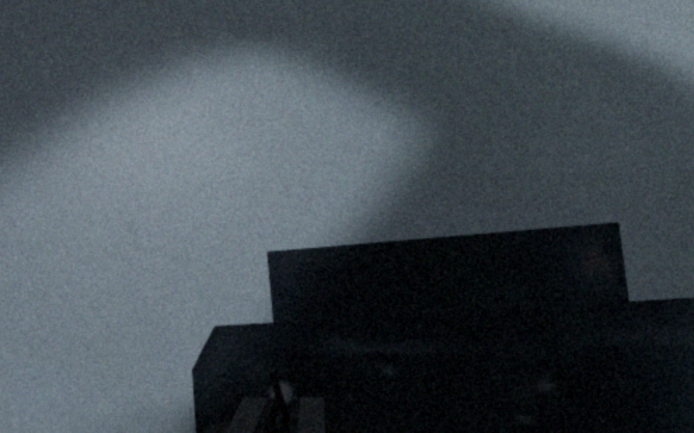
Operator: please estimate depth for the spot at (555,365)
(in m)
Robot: approx. 0.128m
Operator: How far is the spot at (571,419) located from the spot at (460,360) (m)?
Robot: approx. 0.037m
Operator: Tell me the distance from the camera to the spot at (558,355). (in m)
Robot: approx. 0.129m
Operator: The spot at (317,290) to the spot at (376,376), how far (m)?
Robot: approx. 0.030m
